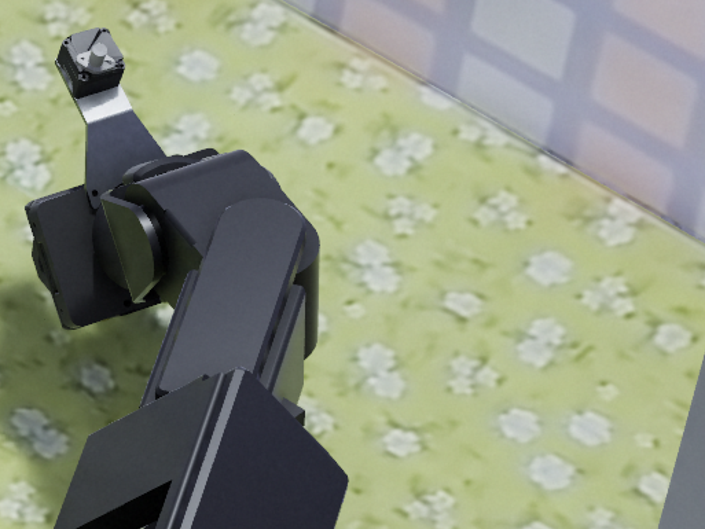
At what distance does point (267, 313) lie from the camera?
236.3cm

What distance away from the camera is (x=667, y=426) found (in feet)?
8.700

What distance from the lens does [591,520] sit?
8.554 ft

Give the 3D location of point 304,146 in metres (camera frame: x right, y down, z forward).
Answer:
(-0.026, -0.063, 2.743)

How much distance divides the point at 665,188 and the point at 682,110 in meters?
0.058

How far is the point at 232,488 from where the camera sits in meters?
2.243

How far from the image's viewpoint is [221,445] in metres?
2.250

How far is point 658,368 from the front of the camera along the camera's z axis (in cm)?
267.5

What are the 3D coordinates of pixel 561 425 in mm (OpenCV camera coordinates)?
(108, 83, 2644)

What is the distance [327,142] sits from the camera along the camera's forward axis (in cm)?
274.6

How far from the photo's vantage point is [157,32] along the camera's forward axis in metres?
2.784

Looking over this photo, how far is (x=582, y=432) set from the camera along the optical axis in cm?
264.3

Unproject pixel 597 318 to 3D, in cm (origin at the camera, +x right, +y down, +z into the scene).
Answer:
(12.8, 2.8, 269.2)
